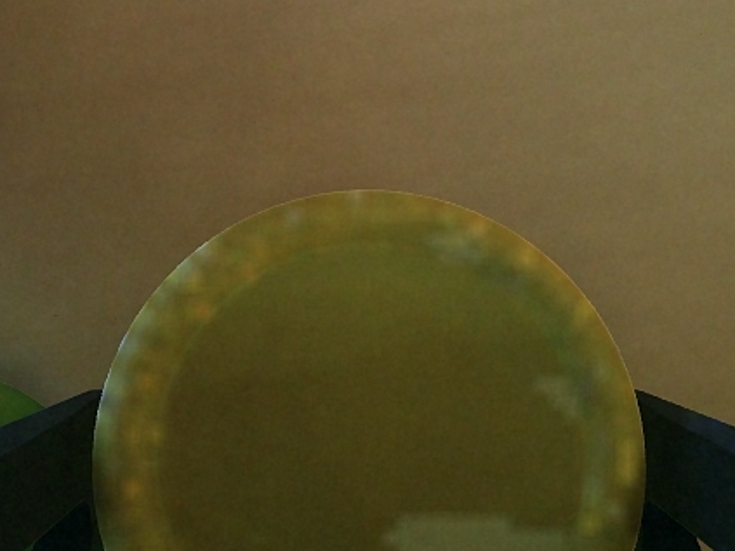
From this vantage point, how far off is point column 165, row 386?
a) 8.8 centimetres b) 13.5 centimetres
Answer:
a)
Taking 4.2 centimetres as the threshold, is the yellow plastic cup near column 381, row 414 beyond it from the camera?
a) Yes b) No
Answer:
a)
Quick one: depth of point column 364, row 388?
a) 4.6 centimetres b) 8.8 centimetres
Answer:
b)
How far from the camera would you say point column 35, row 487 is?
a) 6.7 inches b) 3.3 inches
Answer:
b)
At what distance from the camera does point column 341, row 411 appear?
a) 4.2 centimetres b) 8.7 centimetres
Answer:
b)
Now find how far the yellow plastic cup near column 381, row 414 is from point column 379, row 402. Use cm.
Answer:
0.1 centimetres
